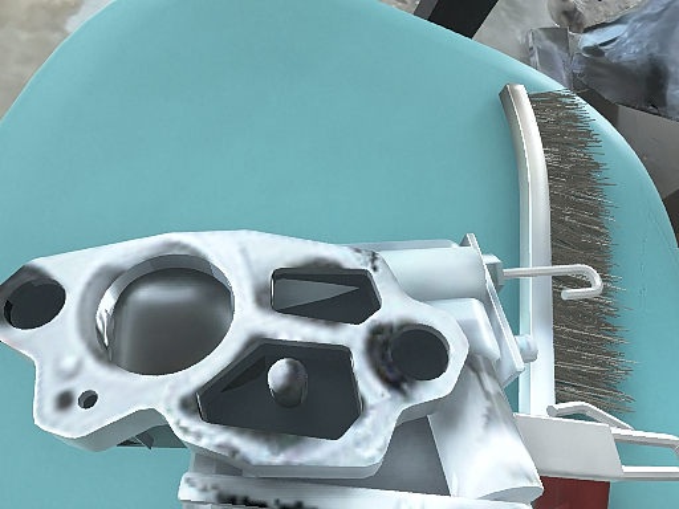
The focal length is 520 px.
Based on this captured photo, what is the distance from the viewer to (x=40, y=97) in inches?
6.74

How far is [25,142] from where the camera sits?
16.3cm

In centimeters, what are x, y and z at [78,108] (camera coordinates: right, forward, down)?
(-8.6, 17.1, -4.8)

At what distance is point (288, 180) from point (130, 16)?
85 mm

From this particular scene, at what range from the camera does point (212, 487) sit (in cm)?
7.1

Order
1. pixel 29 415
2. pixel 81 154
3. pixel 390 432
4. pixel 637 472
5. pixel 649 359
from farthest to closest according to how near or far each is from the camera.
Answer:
pixel 649 359, pixel 81 154, pixel 29 415, pixel 637 472, pixel 390 432

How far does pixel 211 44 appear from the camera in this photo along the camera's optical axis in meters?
0.20

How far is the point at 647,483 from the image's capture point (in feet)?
0.60

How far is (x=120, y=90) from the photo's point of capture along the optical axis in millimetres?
178

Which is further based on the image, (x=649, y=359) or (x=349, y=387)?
(x=649, y=359)

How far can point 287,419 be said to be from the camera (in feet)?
0.25

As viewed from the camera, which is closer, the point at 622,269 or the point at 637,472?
the point at 637,472

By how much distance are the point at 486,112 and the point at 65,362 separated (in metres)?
0.20

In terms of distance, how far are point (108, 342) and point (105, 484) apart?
74mm

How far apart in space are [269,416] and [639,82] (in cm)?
81.3

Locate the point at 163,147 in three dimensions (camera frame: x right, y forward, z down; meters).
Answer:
(-0.059, 0.176, -0.036)

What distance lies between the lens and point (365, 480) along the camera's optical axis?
0.266ft
